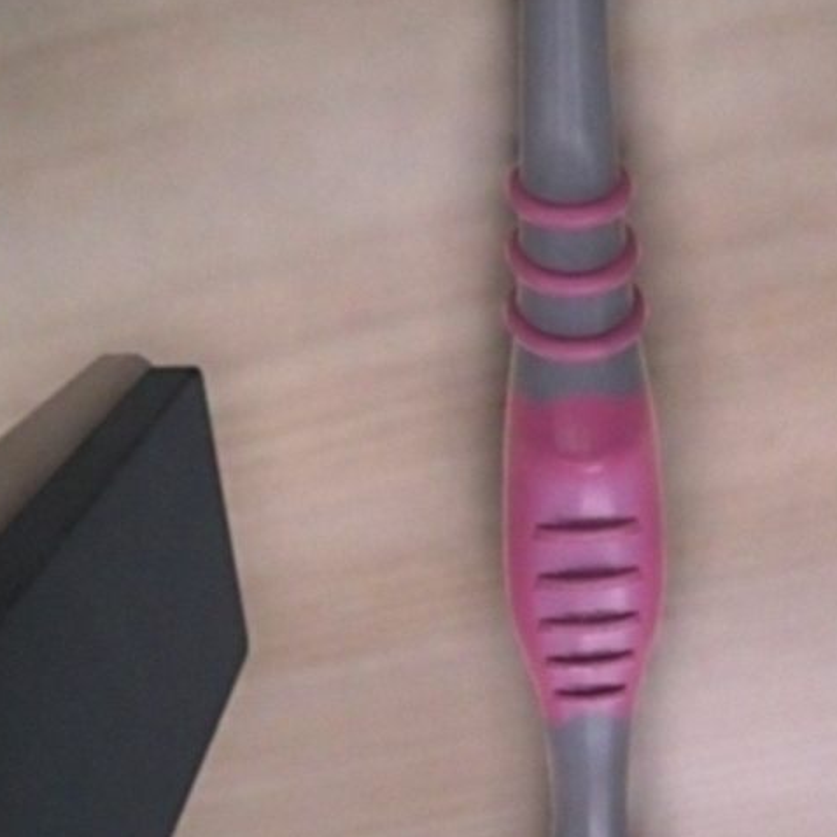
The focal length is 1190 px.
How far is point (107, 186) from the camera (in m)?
0.084
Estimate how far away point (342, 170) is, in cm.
8.4
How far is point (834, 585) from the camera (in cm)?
11.4
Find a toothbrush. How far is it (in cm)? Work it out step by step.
Position in the image: (601, 487)
Opposite edges: (504, 450), (658, 450)
Span in the image = 658 − 504 = 154 px
True span ≈ 1.2 cm
Depth = focal length × true span / span in the image = 1190 × 1.2 / 154 = 9.3 cm
